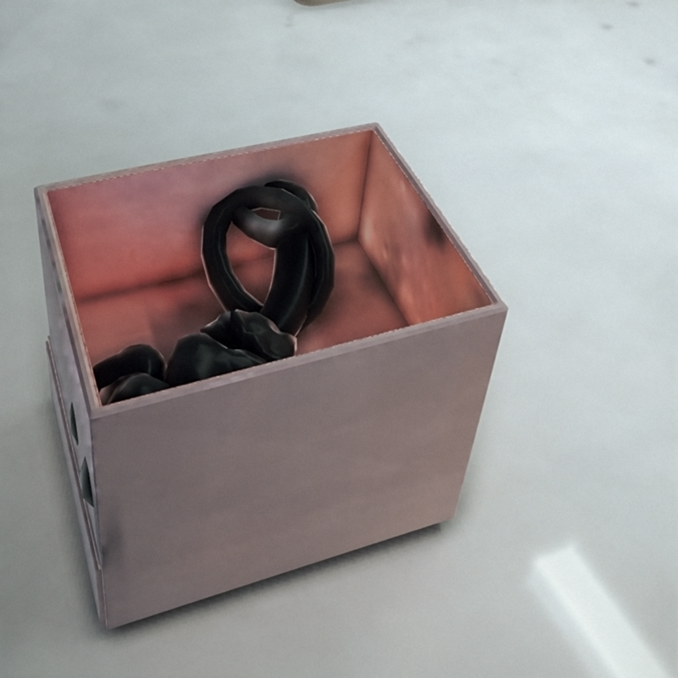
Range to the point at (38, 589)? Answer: 9.5 inches
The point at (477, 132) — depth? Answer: 15.1 inches
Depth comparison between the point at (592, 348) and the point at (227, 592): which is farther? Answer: the point at (592, 348)
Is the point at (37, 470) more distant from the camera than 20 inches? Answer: no
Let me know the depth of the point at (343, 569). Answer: 9.8 inches
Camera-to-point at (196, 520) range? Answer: 8.6 inches
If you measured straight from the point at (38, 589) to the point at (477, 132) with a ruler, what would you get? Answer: 8.5 inches
